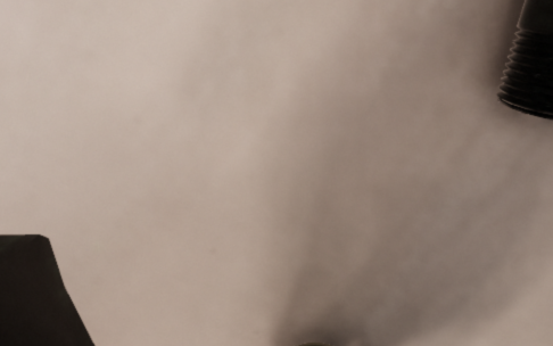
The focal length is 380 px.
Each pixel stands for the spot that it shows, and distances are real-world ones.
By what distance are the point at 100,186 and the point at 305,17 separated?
7.8 centimetres

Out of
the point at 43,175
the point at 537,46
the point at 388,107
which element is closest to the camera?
the point at 537,46

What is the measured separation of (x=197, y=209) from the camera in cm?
12.0

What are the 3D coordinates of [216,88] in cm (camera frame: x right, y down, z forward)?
(-1.6, -2.3, 10.3)

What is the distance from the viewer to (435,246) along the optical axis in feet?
0.38

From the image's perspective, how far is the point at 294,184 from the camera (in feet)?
0.37

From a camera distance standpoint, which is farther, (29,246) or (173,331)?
(173,331)

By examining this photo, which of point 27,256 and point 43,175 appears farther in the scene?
point 43,175

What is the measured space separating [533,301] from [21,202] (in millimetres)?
163

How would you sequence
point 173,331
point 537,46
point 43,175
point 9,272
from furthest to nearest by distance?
1. point 173,331
2. point 43,175
3. point 537,46
4. point 9,272

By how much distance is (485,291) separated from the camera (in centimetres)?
12.0

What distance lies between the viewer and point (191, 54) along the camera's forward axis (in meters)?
0.10

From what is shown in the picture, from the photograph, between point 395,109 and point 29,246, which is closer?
point 29,246

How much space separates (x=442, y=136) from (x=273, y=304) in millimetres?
77

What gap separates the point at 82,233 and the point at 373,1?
11.1 cm

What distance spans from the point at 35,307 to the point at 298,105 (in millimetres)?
82

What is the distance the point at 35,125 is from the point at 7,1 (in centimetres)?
3.3

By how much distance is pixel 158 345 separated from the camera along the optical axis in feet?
0.47

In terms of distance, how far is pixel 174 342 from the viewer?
143mm

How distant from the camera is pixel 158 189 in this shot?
0.12m

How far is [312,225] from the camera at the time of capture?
11.7 centimetres

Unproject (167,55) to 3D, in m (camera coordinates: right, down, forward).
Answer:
(-0.028, -0.031, 0.101)

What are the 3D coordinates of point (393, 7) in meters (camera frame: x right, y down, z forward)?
(0.029, -0.041, 0.088)
